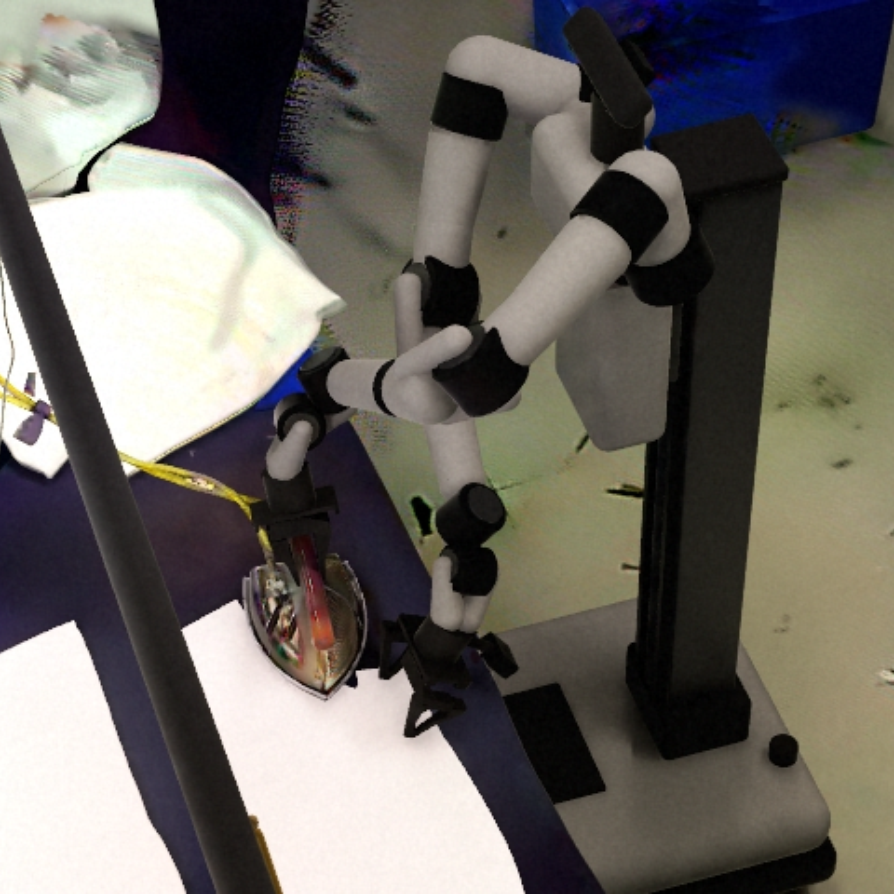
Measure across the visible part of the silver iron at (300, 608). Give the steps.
True size ≈ 17.4 cm
Edge pixels: (249, 573), (363, 652)
Size in the image = √((363 − 249)² + (652 − 573)²) = 139 px
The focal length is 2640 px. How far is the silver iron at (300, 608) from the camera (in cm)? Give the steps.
Depth = focal length × true size ÷ size in the image = 2640 × 17.4 ÷ 139 = 330.5 cm
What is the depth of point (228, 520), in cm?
332.8
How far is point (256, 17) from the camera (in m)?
4.097
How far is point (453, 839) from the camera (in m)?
2.956
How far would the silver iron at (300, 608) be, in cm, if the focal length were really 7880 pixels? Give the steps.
Depth = focal length × true size ÷ size in the image = 7880 × 17.4 ÷ 139 = 986.4 cm
